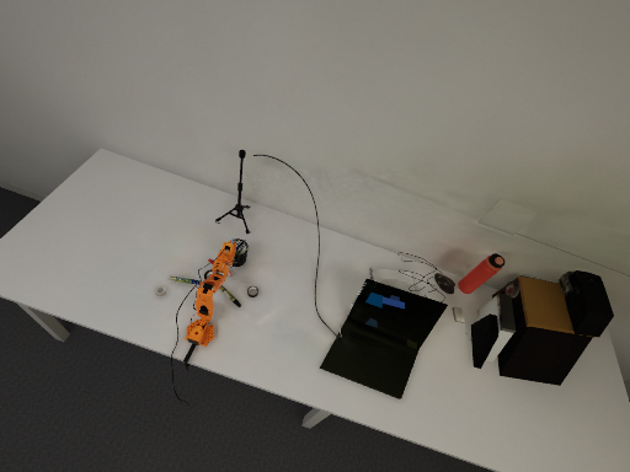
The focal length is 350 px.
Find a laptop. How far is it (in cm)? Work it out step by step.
Location: (380, 309)
Endpoints: (360, 383), (405, 291)
Apparent size = sqrt((405 - 360)**2 + (383 - 291)**2) = 102 px
True size ~ 40.3 cm
Distance from the camera = focal length * true size / apparent size = 350 * 40.3 / 102 = 138.3 cm
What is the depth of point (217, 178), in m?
1.73
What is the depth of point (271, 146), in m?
1.48
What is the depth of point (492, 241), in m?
1.56
